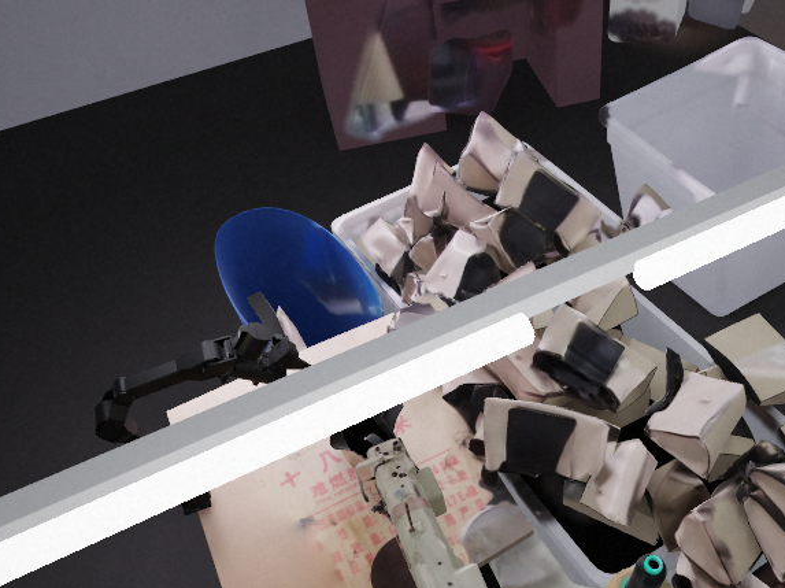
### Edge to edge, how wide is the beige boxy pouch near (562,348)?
0.19 m

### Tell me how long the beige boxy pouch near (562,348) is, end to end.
0.28 m

